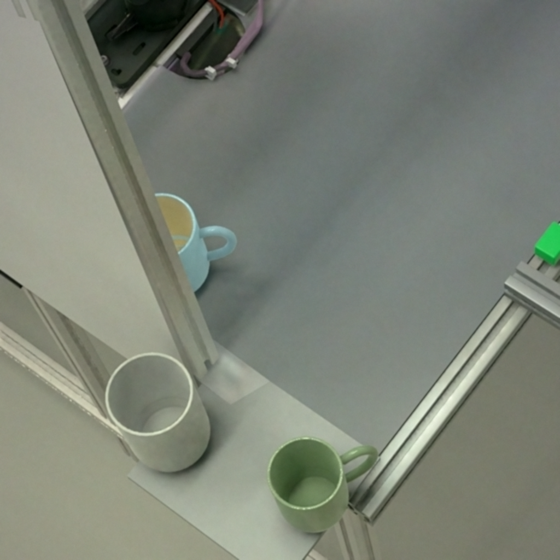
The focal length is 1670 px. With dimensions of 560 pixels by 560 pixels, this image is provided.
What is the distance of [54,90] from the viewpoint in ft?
3.783

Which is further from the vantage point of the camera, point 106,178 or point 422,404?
point 422,404

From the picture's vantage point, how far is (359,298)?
1636 mm

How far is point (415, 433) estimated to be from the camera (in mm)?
1586

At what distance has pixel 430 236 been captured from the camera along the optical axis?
5.430 feet

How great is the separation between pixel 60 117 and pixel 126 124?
48 millimetres

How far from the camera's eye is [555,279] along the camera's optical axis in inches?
64.31

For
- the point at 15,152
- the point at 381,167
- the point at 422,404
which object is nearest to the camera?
the point at 15,152

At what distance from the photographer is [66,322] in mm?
1978

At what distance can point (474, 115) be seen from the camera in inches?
67.13

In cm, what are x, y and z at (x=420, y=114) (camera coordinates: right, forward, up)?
(14.4, 171.2, 17.0)

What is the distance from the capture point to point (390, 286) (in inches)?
64.49

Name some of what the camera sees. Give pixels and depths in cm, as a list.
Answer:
- pale cylindrical container (171, 413): 160.2 cm
- green mug (301, 495): 155.3 cm

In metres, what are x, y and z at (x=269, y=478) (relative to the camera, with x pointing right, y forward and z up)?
(-0.009, 1.472, -0.175)

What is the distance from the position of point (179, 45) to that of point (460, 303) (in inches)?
16.74

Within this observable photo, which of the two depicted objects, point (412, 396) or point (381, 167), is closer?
point (412, 396)

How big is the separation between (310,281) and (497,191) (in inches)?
8.21

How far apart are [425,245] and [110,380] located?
35.6cm
